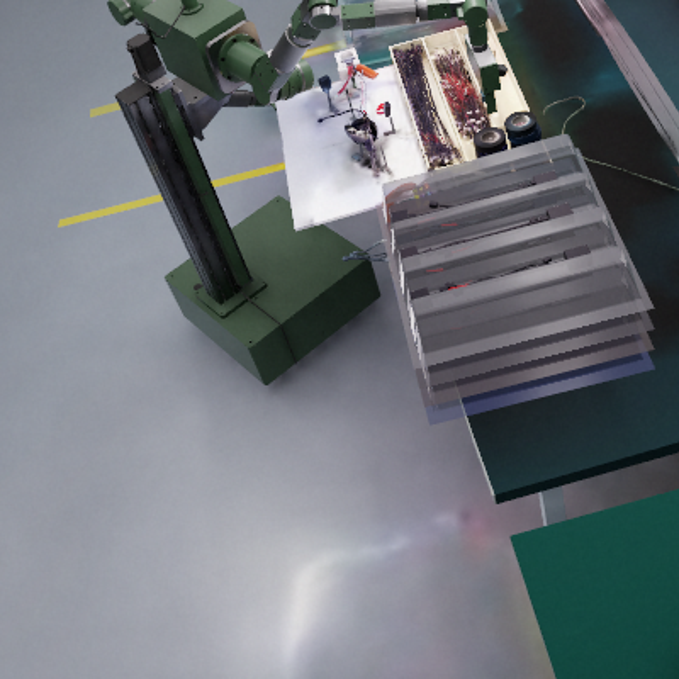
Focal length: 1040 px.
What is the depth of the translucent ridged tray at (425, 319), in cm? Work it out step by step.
True size ≈ 47.2 cm
Edge pixels: (392, 276), (612, 220)
Size in pixels = sqrt((612 - 392)^2 + (276 - 220)^2) = 227 px
Depth = focal length * true size / size in pixels = 1040 * 47.2 / 227 = 216.2 cm
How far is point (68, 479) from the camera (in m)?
3.35
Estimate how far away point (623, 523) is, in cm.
193.5
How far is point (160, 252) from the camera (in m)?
4.01
